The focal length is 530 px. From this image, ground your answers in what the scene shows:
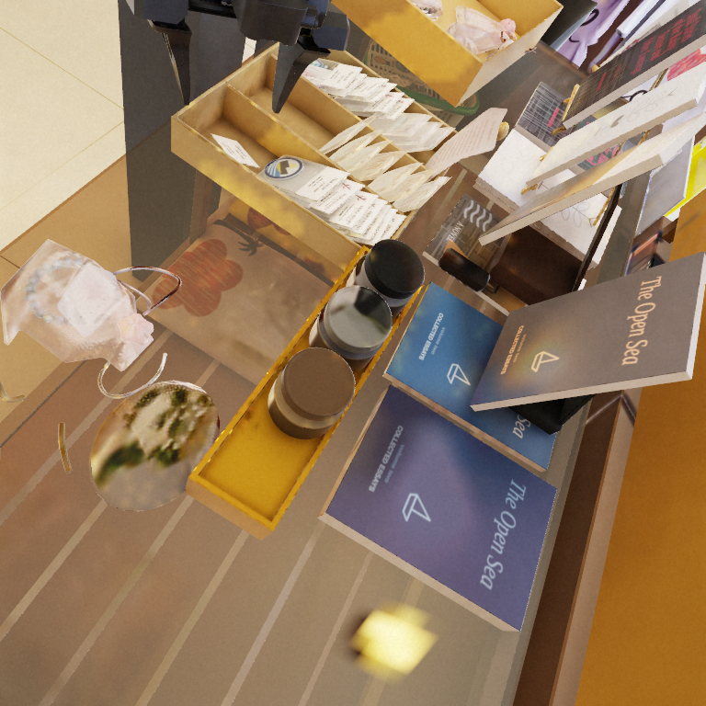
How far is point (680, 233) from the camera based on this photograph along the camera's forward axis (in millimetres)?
720

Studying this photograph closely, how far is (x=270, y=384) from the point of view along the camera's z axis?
0.465 metres

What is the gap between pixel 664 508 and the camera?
1.480ft

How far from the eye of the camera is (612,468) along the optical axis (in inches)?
22.49

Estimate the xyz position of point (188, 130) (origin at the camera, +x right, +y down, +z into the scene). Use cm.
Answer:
(-17.4, -23.7, 56.4)

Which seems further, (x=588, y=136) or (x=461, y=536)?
(x=588, y=136)

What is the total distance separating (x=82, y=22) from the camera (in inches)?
68.59

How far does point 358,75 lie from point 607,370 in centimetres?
50.2

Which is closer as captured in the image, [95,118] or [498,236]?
[498,236]

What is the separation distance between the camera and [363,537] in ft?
1.504

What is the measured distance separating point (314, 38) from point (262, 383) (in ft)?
1.020

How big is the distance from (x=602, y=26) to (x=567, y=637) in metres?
1.744

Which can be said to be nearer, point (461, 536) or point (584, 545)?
point (461, 536)

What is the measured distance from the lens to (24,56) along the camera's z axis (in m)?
1.606

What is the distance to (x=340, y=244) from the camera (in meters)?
0.580

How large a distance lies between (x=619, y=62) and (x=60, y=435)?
89.8 cm

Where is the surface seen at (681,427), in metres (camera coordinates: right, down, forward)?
(0.304, 0.068, 0.492)
